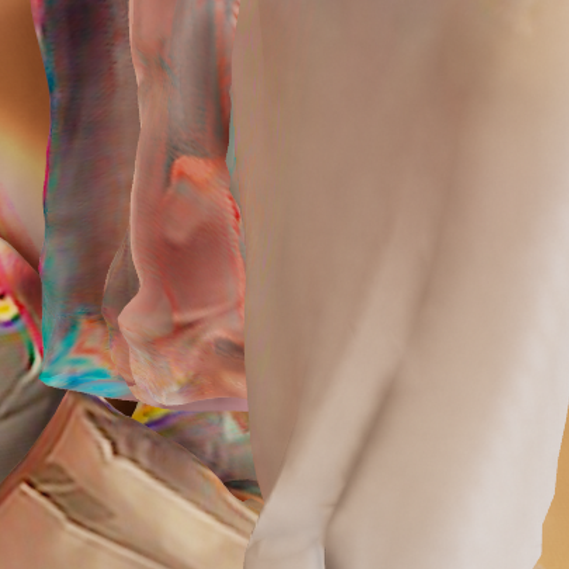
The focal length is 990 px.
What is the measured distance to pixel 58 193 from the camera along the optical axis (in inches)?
13.48

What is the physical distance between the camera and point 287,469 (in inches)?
4.09

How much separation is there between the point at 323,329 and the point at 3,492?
32.8 cm

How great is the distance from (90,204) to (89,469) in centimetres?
11.9

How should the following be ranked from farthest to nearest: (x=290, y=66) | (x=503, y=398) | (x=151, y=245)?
(x=151, y=245)
(x=290, y=66)
(x=503, y=398)

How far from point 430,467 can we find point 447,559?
10 millimetres

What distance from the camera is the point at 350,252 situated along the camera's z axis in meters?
0.11

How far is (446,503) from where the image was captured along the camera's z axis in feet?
0.32

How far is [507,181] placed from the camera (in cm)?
9.1

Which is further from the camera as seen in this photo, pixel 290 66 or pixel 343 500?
pixel 290 66

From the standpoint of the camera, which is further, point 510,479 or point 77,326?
point 77,326

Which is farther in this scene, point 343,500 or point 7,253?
point 7,253

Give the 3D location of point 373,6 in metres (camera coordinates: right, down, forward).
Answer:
(0.010, -0.032, 0.115)

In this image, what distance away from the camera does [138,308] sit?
0.28 meters

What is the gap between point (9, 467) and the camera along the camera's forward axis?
1.430 ft

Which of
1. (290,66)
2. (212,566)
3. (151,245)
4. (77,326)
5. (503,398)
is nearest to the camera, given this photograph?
(503,398)

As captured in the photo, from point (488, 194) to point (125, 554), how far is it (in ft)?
1.11

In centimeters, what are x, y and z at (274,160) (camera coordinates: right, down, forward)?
(-0.1, -1.9, 15.2)

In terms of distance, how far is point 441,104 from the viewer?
0.10m

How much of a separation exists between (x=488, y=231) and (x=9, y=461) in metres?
0.38

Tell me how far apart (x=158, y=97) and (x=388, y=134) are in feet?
0.53

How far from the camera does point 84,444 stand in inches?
15.77

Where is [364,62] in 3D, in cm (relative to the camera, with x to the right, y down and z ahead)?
(0.9, -2.6, 11.5)
